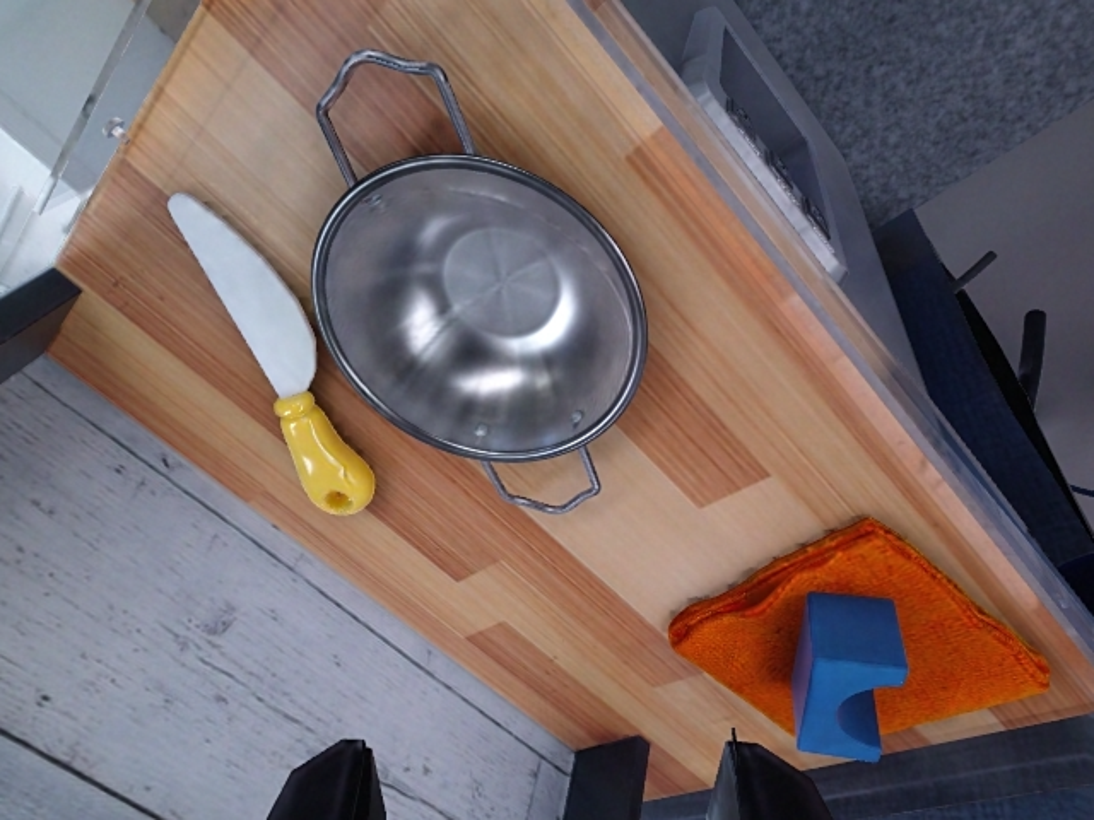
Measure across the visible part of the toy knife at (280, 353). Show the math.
Real size ≈ 12.0 cm
Edge pixels: (210, 208), (357, 510)
Size in the image = √((357 - 210)² + (510 - 208)²) = 336 px
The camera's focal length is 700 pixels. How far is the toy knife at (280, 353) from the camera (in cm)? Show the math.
Distance from the camera = focal length × real size / size in the image = 700 × 12.0 / 336 = 25.0 cm
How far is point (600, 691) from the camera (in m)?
0.349
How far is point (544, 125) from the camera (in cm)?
18.9
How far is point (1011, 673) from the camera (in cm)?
26.2
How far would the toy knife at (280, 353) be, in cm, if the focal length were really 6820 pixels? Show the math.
Distance from the camera = focal length × real size / size in the image = 6820 × 12.0 / 336 = 243.6 cm
